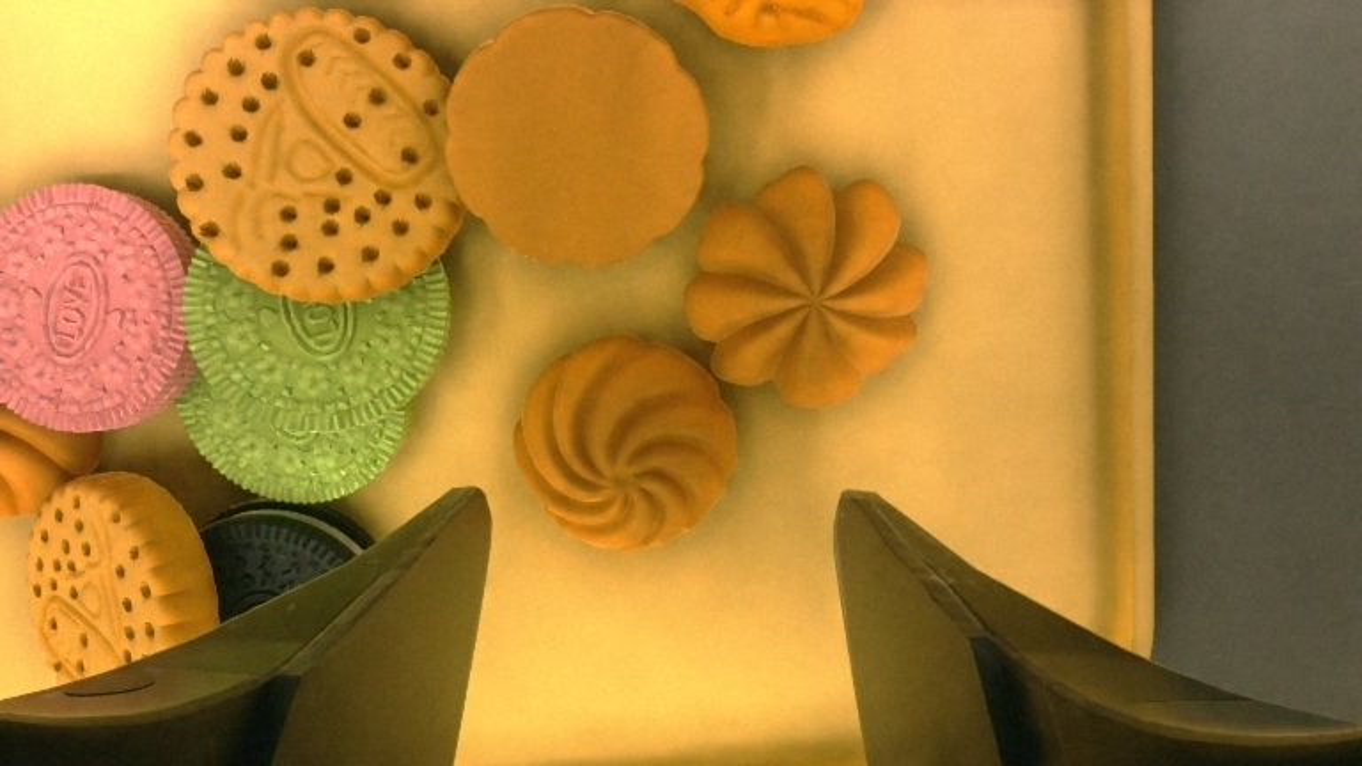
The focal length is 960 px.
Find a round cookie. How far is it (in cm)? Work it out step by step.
Position in the image: (609, 144)
Opposite edges: (577, 5), (577, 265)
Size in pixels = 265 - 5 = 260 px
Real size ≈ 4.2 cm
Depth = focal length * real size / size in pixels = 960 * 4.2 / 260 = 15.5 cm
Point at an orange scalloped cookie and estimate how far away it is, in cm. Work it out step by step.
Position in the image: (598, 428)
Opposite edges: (532, 492), (719, 392)
Size in pixels = sqrt((719 - 532)^2 + (492 - 392)^2) = 212 px
Real size ≈ 4.0 cm
Depth = focal length * real size / size in pixels = 960 * 4.0 / 212 = 18.1 cm
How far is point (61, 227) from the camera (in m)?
0.17
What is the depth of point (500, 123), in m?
0.15
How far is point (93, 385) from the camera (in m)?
0.17
